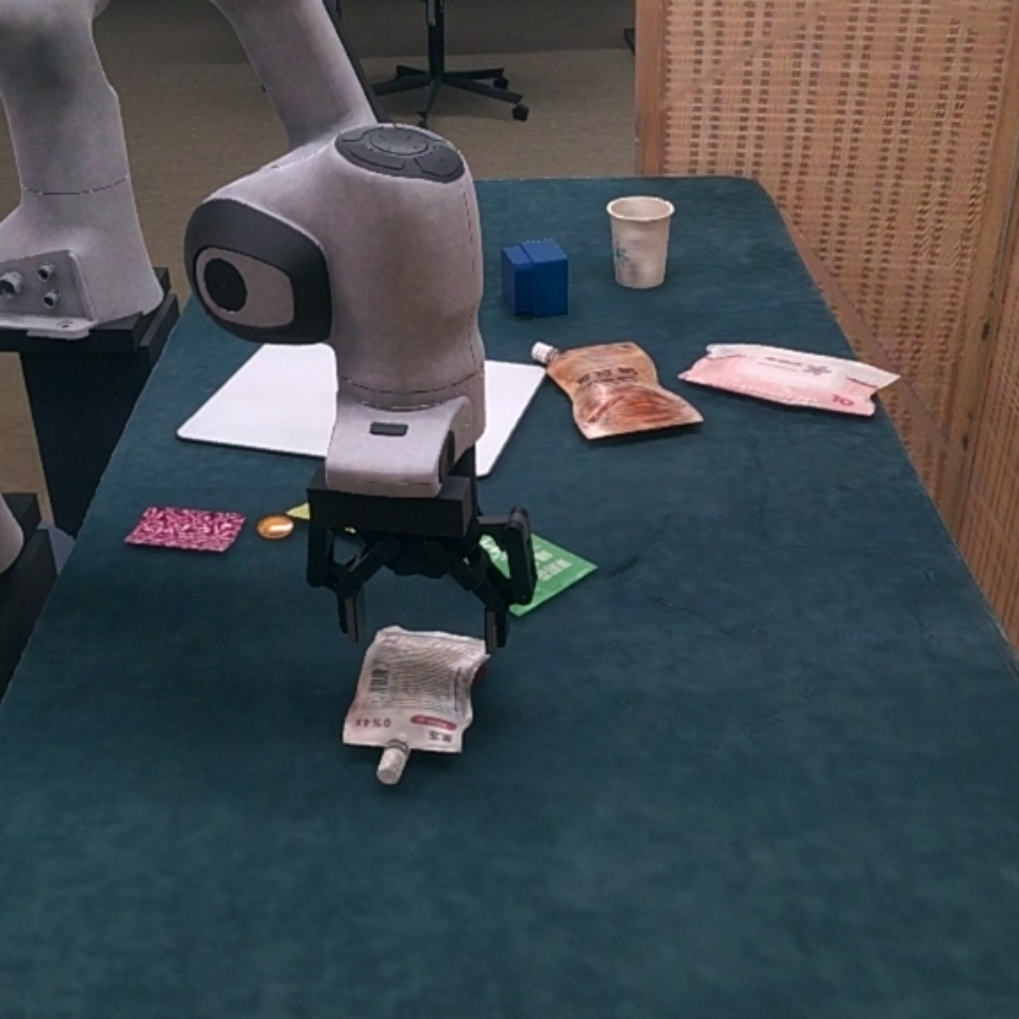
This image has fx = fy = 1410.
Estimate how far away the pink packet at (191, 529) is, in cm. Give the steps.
Physical size ~ 8.5 cm
Opposite edges: (140, 525), (238, 533)
Size in pixels = sqrt((238 - 140)**2 + (533 - 525)**2) = 98 px
Distance from the camera = focal length * physical size / size in pixels = 1410 * 8.5 / 98 = 122.3 cm
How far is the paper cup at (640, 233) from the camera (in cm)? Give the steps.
Physical size ~ 10.5 cm
Opposite edges: (640, 196), (640, 288)
Size in pixels = 288 - 196 = 92 px
Distance from the camera = focal length * physical size / size in pixels = 1410 * 10.5 / 92 = 160.9 cm
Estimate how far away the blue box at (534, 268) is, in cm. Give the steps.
Physical size ~ 8.6 cm
Opposite edges: (534, 240), (534, 317)
Size in pixels = 317 - 240 = 77 px
Distance from the camera = focal length * physical size / size in pixels = 1410 * 8.6 / 77 = 157.5 cm
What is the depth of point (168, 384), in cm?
139.8
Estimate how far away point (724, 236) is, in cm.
170.8
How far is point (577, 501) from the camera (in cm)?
118.9
